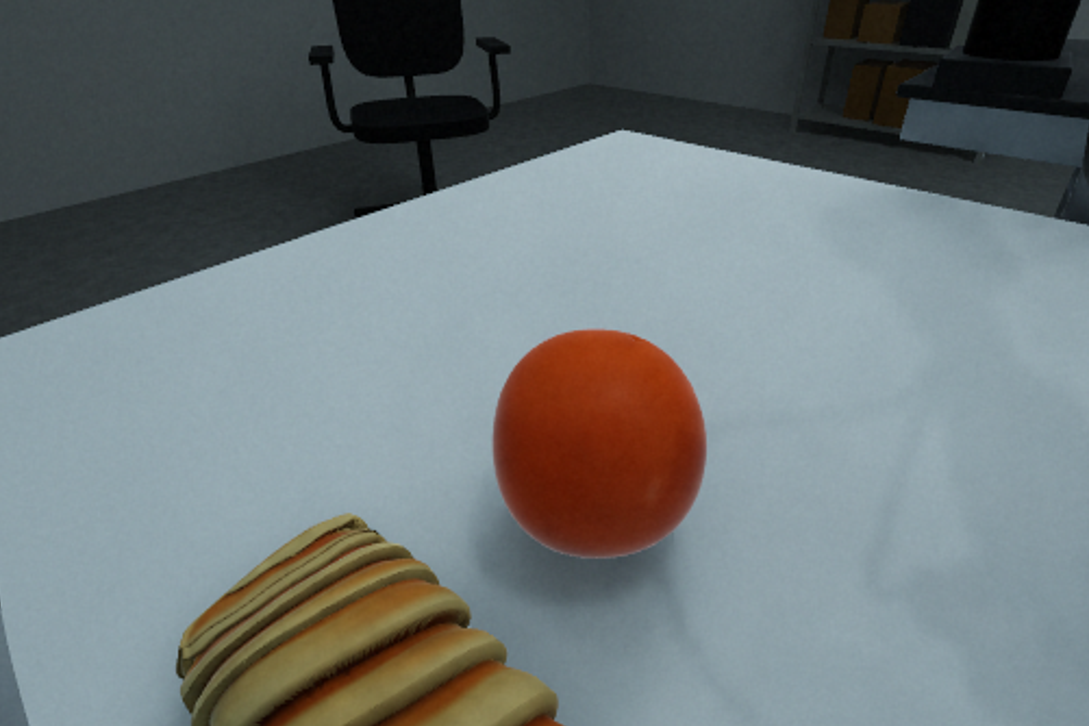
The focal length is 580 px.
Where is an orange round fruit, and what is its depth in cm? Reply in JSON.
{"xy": [579, 485], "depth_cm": 16.9}
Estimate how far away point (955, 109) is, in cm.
51.7
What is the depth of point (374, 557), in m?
0.16
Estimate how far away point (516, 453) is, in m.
0.18
